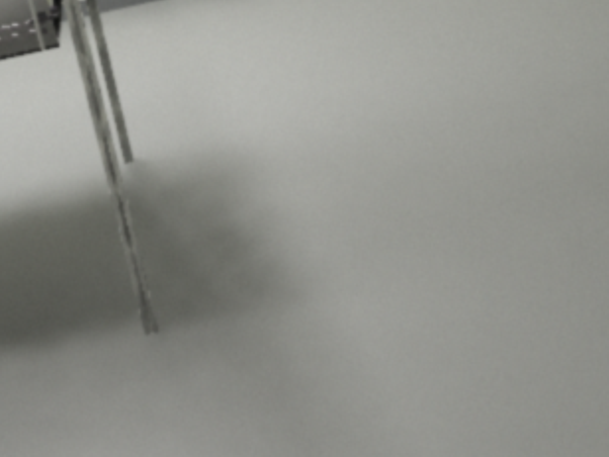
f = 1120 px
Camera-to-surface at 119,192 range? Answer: Roughly 2.34 m.
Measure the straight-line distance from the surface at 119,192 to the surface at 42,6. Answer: approx 0.42 m
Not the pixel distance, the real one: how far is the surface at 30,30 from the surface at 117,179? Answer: Roughly 0.35 m in a straight line.
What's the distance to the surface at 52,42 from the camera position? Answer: I'd say 2.20 m.
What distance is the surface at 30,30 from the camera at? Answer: It's roughly 2.19 m from the lens.
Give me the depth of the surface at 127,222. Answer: Around 2.36 m.
